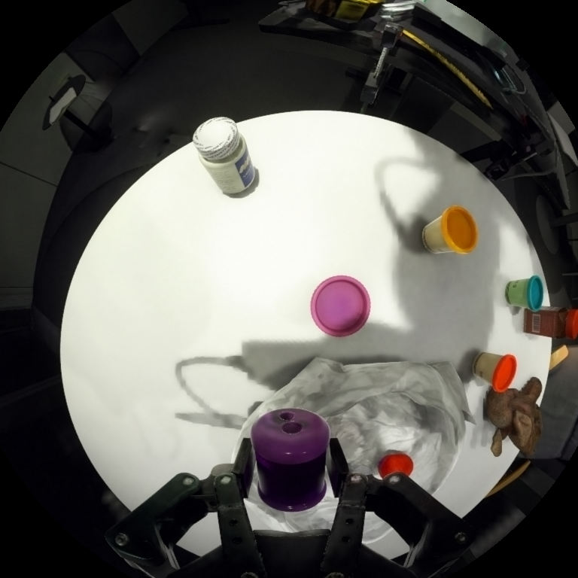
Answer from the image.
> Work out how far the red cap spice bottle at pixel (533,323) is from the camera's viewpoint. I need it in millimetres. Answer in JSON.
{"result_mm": 209}
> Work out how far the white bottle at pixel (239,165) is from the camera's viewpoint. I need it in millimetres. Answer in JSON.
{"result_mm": 186}
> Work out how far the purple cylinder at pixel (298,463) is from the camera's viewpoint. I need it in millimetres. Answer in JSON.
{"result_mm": 91}
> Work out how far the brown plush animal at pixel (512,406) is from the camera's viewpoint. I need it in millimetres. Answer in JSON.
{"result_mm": 203}
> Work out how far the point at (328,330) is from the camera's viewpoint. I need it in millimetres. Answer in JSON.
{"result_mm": 179}
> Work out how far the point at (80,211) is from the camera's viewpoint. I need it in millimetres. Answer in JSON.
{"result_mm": 960}
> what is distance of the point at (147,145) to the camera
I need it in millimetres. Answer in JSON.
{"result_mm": 953}
